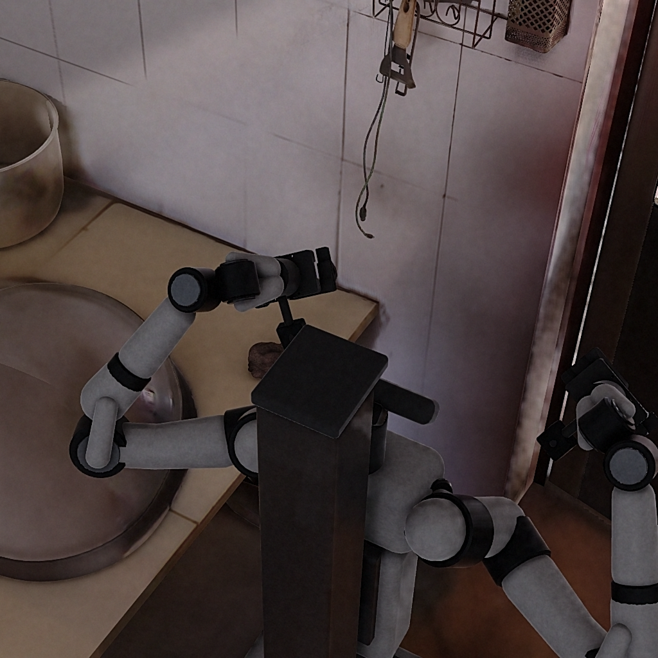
distance from camera to the wire wall rack seen at (479, 1) in feet? Answer in JSON.
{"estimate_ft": 5.8}
Depth difference? the surface at (47, 209) vs. the round greyish-brown cookware seen at (166, 493). [feet] Answer in JSON.
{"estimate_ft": 1.5}
How far does the brown mesh basket seen at (518, 42) lie from the point of view of this shot in feet? Answer in JSON.
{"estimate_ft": 6.0}
Could you estimate how far the peeler seen at (402, 35) is from the camera in feet? Answer in JSON.
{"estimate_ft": 6.0}
Camera-to-surface at (343, 364) range in feet? Answer in JSON.
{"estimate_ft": 4.7}
In this picture, how far from the camera is the surface at (639, 213) in feet? Answer in JSON.
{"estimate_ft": 7.4}
